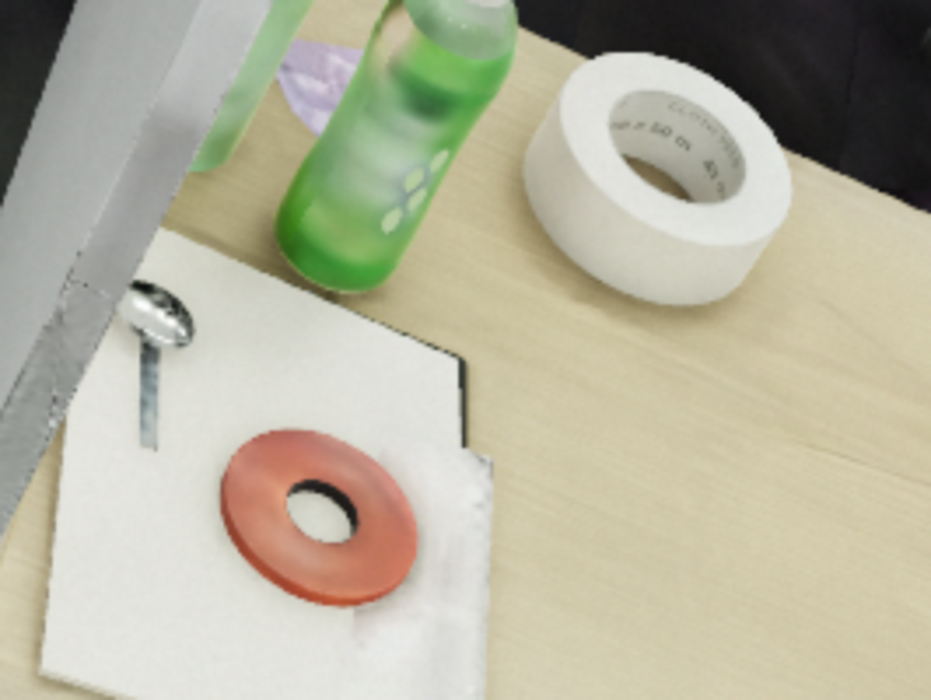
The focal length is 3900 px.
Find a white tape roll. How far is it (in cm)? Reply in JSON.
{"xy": [673, 267], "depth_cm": 200.5}
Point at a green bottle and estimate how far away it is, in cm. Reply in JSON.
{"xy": [428, 36], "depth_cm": 181.3}
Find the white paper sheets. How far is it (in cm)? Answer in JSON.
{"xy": [152, 638], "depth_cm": 174.3}
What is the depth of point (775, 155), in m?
2.060
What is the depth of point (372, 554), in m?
1.816
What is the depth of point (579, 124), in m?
2.008
